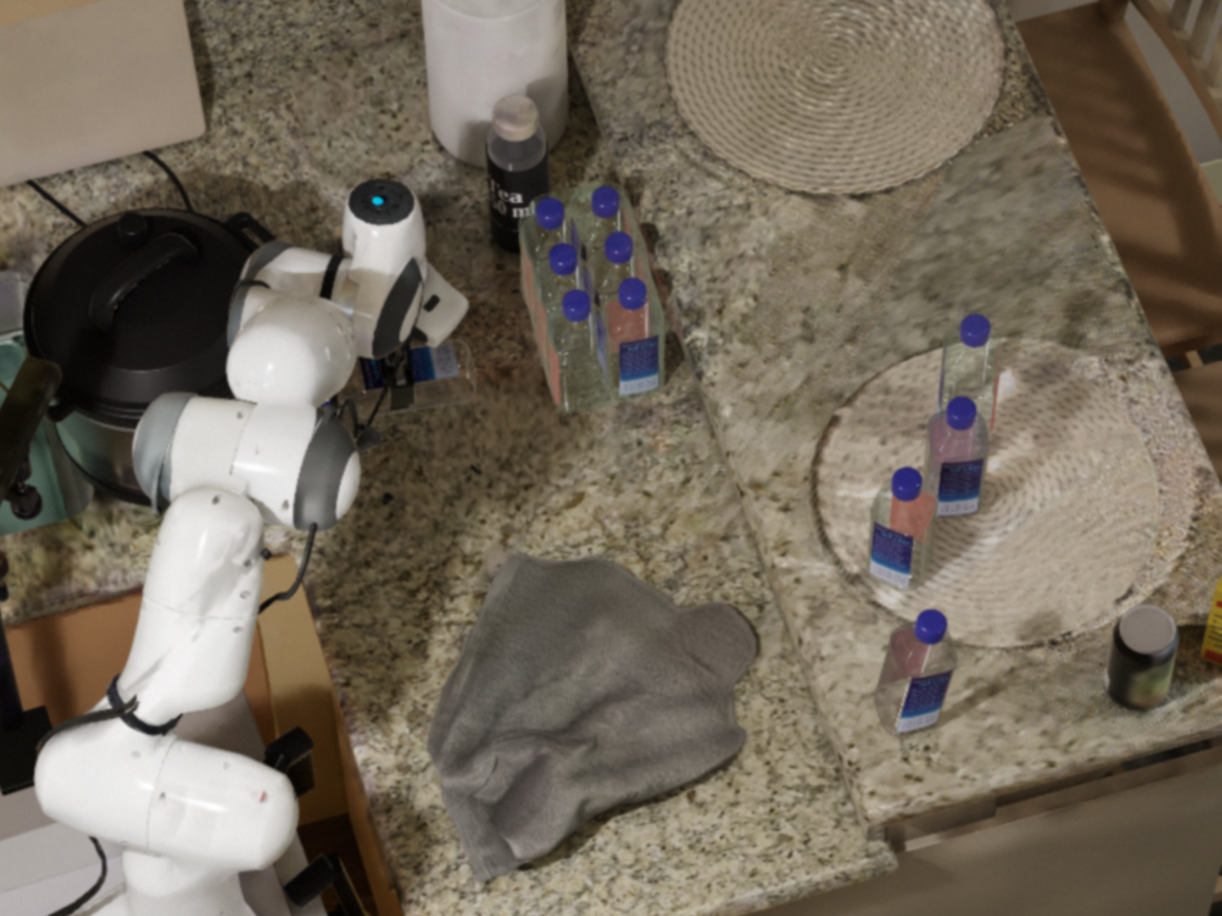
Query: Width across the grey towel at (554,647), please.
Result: 0.37 m wide.
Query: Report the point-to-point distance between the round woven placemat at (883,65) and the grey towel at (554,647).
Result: Roughly 0.80 m.
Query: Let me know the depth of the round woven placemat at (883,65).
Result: That's 4.70 m.
